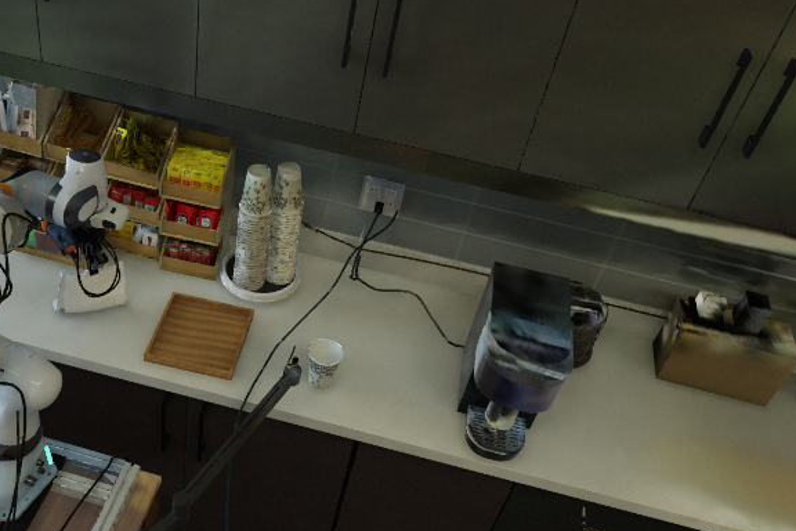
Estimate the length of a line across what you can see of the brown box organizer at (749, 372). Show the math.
Physical size: about 20.9 cm
Edge pixels: (715, 393), (733, 322)
Apparent size = sqrt((733 - 715)^2 + (393 - 322)^2) = 73 px
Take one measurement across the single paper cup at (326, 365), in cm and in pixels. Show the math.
Physical size: about 12.7 cm
Edge pixels: (326, 338), (326, 388)
Apparent size = 388 - 338 = 50 px
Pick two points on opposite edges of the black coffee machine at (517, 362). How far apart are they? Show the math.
Physical size: about 39.9 cm
Edge pixels: (502, 429), (538, 271)
Apparent size = sqrt((538 - 502)^2 + (429 - 271)^2) = 162 px
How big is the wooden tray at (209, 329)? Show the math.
Physical size: about 20.7 cm
Edge pixels: (163, 326), (239, 343)
Apparent size = sqrt((239 - 163)^2 + (343 - 326)^2) = 78 px
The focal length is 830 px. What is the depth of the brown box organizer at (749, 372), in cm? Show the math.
Depth = focal length * physical size / apparent size = 830 * 20.9 / 73 = 237.6 cm
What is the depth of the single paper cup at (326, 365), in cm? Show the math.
Depth = focal length * physical size / apparent size = 830 * 12.7 / 50 = 210.8 cm
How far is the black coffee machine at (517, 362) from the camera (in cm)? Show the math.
Depth = focal length * physical size / apparent size = 830 * 39.9 / 162 = 204.4 cm
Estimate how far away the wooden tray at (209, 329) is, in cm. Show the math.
Depth = focal length * physical size / apparent size = 830 * 20.7 / 78 = 220.3 cm
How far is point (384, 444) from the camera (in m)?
2.062
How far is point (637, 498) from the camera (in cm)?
200.4
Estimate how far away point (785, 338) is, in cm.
221.9
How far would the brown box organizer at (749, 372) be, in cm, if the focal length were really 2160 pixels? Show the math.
Depth = focal length * physical size / apparent size = 2160 * 20.9 / 73 = 618.4 cm
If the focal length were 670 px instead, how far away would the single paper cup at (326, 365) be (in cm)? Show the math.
Depth = focal length * physical size / apparent size = 670 * 12.7 / 50 = 170.2 cm
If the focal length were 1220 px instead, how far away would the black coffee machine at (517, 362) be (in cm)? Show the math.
Depth = focal length * physical size / apparent size = 1220 * 39.9 / 162 = 300.5 cm
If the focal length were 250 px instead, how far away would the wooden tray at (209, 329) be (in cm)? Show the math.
Depth = focal length * physical size / apparent size = 250 * 20.7 / 78 = 66.3 cm
